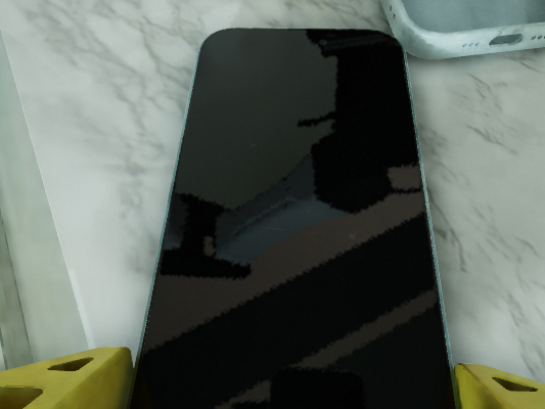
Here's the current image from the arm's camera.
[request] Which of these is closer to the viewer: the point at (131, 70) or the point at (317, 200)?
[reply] The point at (317, 200).
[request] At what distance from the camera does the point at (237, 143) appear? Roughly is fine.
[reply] 12 cm.
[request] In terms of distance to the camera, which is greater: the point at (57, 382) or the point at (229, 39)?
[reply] The point at (229, 39).
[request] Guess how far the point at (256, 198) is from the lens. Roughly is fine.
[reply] 11 cm.
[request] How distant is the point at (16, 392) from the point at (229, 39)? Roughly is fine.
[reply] 12 cm.
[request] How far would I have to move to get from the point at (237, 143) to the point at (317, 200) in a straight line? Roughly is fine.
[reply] 3 cm.
